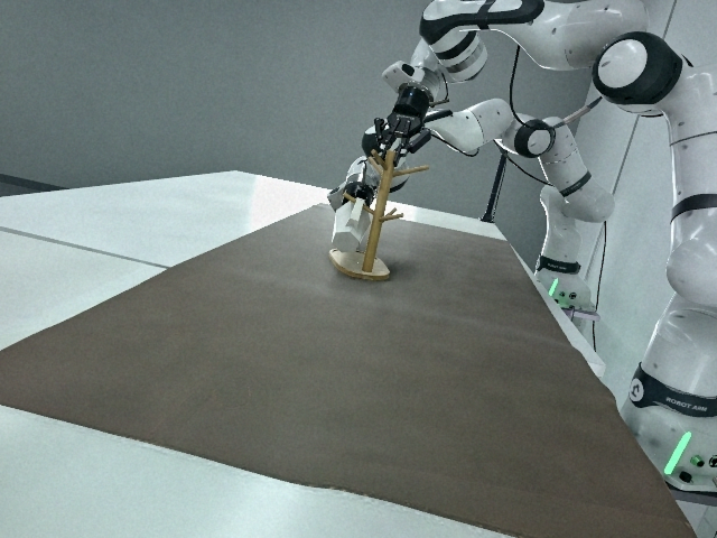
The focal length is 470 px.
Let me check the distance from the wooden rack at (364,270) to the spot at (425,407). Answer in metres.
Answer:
0.524 m
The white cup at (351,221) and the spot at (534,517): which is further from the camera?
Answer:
the white cup at (351,221)
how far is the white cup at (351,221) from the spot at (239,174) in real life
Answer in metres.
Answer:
1.576 m
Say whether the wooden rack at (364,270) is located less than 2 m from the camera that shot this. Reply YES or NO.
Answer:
YES
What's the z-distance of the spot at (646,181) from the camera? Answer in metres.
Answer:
2.135 m
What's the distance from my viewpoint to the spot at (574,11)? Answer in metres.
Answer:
0.808 m
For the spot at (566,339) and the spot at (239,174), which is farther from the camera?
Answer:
the spot at (239,174)
